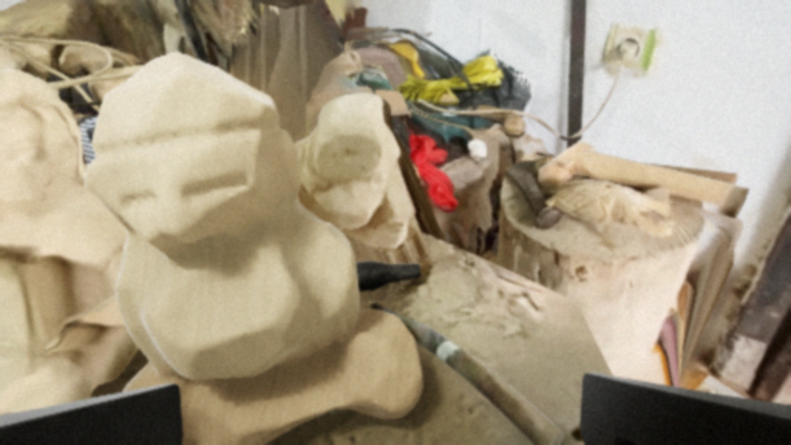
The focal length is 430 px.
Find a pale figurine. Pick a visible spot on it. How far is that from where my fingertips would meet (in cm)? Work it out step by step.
Where the fingertips would meet: pixel (379, 407), depth ≈ 9.7 cm
Pale figurine: pixel (226, 314), depth ≈ 16.6 cm
Ahead = object depth - fingertip depth = 16.6 - 9.7 = 6.9 cm
Right of the fingertips ≈ -6.1 cm
Down from the fingertips ≈ -0.6 cm
Straight-line distance = sqrt(ahead^2 + right^2 + down^2) = sqrt(6.9^2 + (-6.1)^2 + (-0.6)^2) = 9.2 cm
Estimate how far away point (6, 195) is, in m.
0.200
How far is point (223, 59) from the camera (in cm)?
95.4
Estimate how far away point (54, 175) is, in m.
0.207
